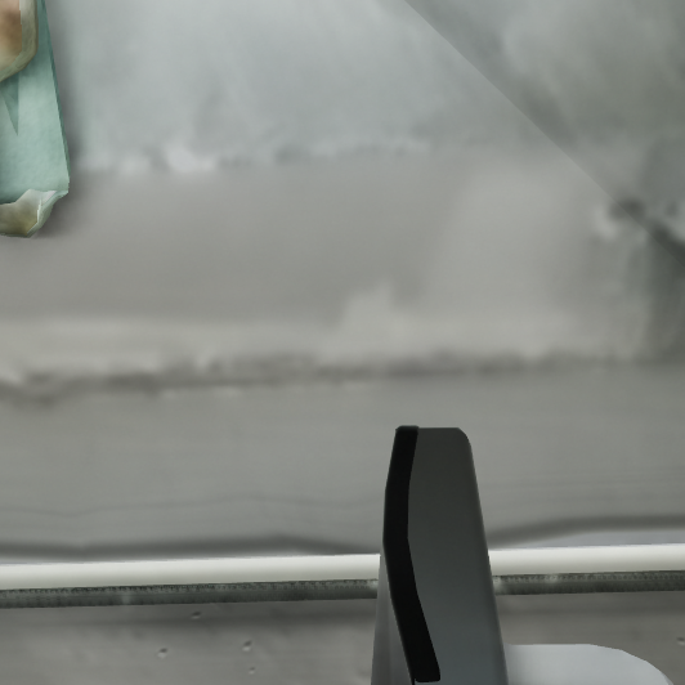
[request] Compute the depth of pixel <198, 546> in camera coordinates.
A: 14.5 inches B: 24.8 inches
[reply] A
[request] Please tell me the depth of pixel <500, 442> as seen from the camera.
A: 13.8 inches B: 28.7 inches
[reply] A
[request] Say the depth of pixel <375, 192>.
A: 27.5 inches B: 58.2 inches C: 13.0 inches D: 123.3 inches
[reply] C
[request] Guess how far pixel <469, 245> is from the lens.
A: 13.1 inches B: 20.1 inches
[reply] A
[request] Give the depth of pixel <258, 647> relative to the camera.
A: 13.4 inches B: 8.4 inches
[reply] A
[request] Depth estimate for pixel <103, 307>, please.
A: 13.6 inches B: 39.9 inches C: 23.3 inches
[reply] A
